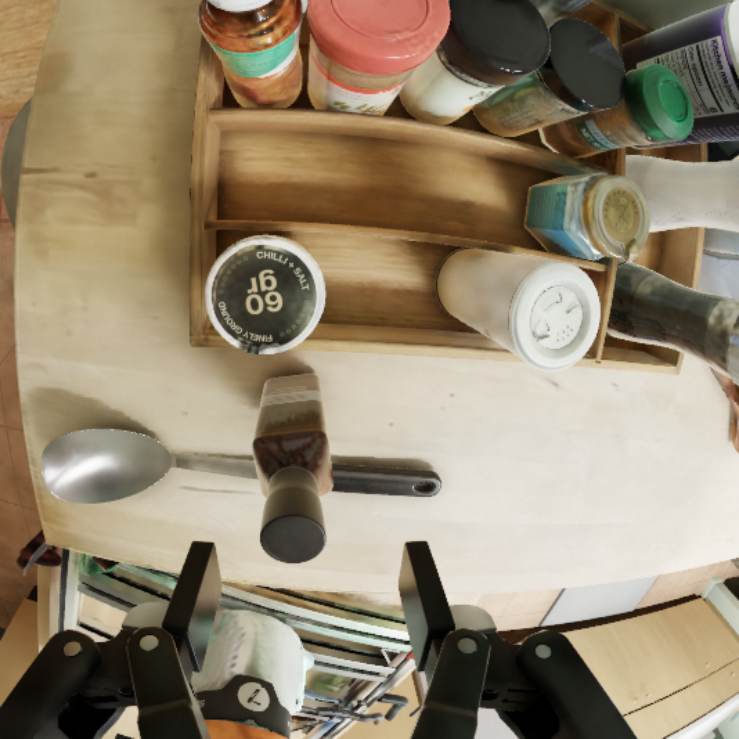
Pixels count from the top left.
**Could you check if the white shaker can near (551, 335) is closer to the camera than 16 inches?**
yes

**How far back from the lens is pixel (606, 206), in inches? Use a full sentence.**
Measured from the camera, pixel (606, 206) is 7.9 inches away.

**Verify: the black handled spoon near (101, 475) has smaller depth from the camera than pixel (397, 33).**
no

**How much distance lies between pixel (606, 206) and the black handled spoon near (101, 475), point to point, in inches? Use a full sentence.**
Taking depth into account, pixel (606, 206) and the black handled spoon near (101, 475) are 15.1 inches apart.

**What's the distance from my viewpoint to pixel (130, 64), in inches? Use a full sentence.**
Pixel (130, 64) appears at a camera distance of 8.1 inches.

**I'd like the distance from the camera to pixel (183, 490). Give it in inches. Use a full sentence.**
Seen from the camera, pixel (183, 490) lies at a depth of 12.1 inches.

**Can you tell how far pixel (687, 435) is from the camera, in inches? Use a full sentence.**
The distance from the camera to pixel (687, 435) is 15.0 inches.

